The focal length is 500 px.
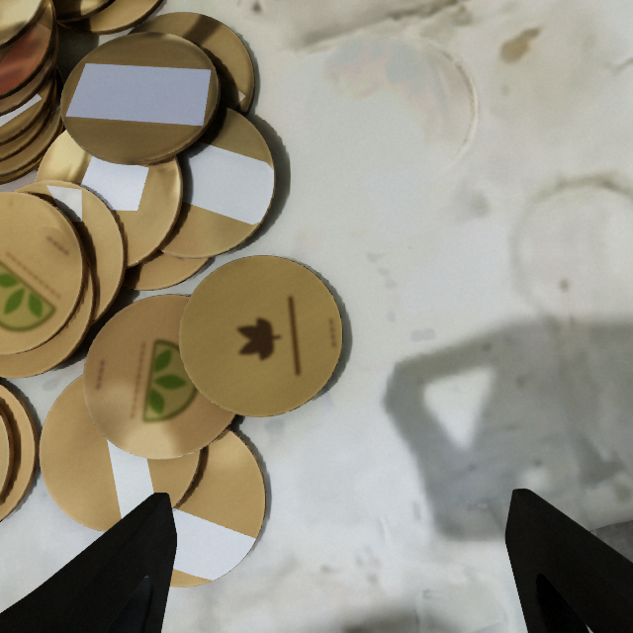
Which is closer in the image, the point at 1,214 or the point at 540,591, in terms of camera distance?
the point at 540,591

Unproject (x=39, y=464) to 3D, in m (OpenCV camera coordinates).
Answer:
(-0.096, 0.051, 0.173)

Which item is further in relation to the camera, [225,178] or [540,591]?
[225,178]

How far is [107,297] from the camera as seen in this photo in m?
0.170

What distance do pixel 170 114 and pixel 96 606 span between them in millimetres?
151

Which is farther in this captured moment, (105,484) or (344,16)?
(344,16)

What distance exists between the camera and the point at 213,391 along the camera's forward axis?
6.53 inches

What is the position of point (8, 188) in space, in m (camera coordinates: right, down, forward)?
(-0.113, -0.047, 0.184)

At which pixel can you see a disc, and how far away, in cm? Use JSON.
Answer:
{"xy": [171, 87], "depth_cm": 17.5}

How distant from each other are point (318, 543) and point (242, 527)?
26 millimetres

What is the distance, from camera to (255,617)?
0.166 m

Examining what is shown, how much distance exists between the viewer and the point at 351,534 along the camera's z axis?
0.168 metres

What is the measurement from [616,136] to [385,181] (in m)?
0.084

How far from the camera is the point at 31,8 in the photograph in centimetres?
17.4

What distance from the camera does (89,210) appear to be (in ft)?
0.566

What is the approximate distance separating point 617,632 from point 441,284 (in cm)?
12.2

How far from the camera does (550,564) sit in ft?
0.269

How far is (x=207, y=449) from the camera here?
16.9 centimetres
